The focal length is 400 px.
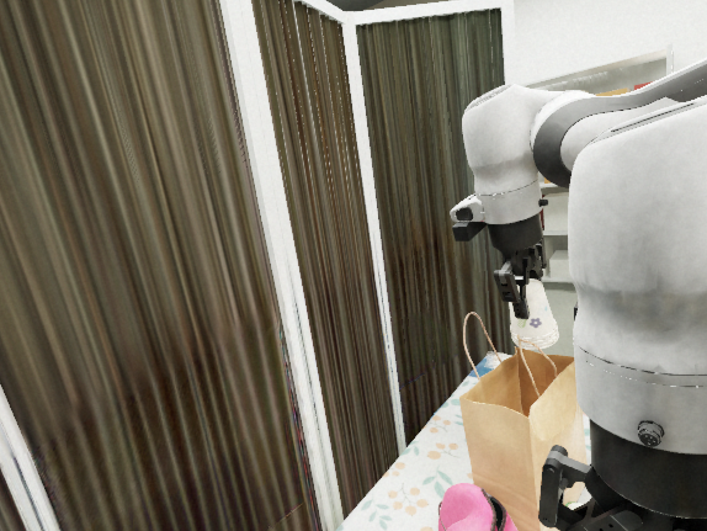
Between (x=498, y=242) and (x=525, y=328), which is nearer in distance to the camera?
(x=498, y=242)

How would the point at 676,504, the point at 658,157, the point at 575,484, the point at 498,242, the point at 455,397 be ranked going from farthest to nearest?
the point at 455,397
the point at 575,484
the point at 498,242
the point at 676,504
the point at 658,157

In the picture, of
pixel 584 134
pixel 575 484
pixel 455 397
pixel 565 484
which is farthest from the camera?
pixel 455 397

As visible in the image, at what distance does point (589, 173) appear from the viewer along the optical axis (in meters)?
0.218

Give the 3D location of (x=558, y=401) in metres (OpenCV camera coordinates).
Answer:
(0.325, 0.215, 0.647)

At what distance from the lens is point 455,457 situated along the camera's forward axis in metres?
0.869

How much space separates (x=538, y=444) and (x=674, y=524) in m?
0.358

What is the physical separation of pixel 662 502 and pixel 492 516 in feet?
1.433

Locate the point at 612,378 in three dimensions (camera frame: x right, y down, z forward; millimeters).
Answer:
(145, 64, 230)

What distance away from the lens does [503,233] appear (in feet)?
1.970

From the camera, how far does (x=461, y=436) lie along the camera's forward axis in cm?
92.9

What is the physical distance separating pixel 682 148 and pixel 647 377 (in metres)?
0.116

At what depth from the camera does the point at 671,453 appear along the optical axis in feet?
0.738

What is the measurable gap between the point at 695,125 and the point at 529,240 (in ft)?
1.390

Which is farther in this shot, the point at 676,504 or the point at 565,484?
the point at 565,484

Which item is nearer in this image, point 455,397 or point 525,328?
point 525,328

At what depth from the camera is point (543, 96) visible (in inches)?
20.80

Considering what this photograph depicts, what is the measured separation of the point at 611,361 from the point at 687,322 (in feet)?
0.136

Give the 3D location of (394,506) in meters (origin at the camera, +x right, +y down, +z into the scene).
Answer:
(0.079, 0.459, 0.767)

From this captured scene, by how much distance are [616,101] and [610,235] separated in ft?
0.993

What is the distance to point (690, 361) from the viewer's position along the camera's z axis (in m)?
0.205

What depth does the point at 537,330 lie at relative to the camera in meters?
0.659

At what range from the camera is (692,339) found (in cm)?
20.5
